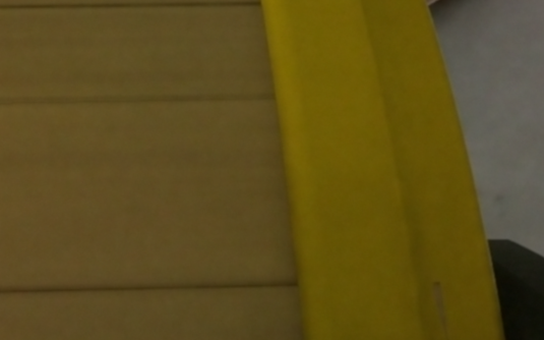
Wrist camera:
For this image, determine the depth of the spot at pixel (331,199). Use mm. Around 72 mm.
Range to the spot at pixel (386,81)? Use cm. Looks like 7.9 cm.
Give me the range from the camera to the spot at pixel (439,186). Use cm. 7.6 cm, roughly.
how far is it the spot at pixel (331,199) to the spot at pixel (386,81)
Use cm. I'd say 1.2 cm.
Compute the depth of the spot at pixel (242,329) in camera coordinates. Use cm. Looks like 6.8 cm.
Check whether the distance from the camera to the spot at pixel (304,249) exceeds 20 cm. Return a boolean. False
